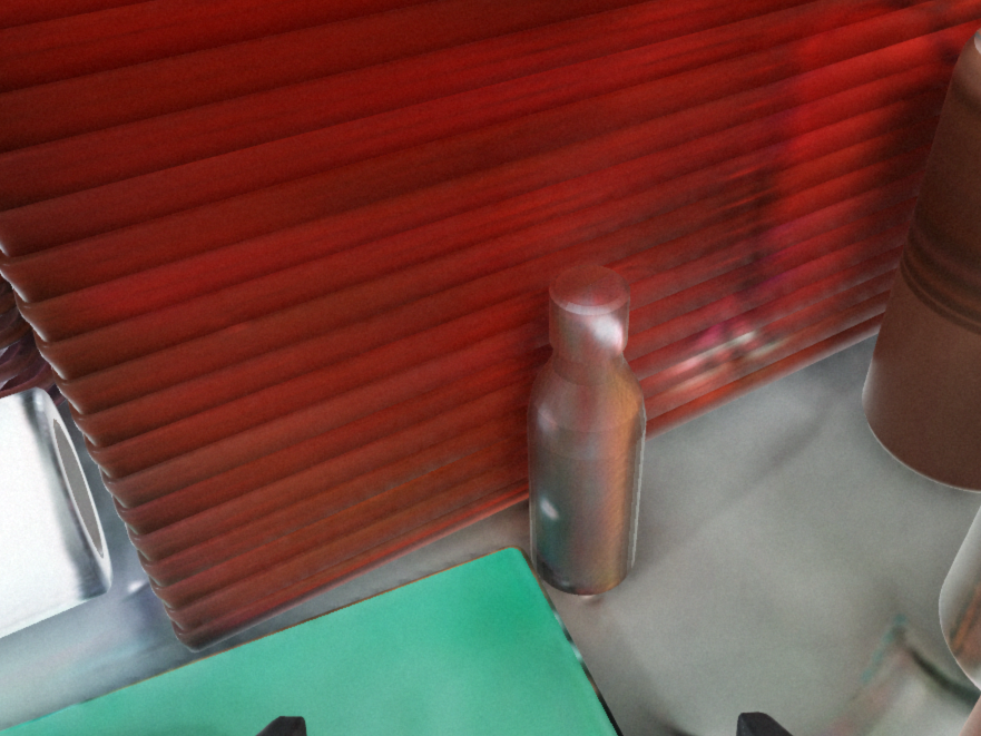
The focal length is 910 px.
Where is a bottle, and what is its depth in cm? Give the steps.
Location: (585, 493)
Endpoints: (528, 471), (641, 475)
Span in the image = √((641 - 528)² + (475 - 471)²) = 113 px
Actual span ≈ 3.2 cm
Depth = focal length · actual span / span in the image = 910 · 3.2 / 113 = 25.8 cm
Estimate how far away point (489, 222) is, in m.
0.224
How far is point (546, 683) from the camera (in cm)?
24.1
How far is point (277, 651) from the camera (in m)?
0.249
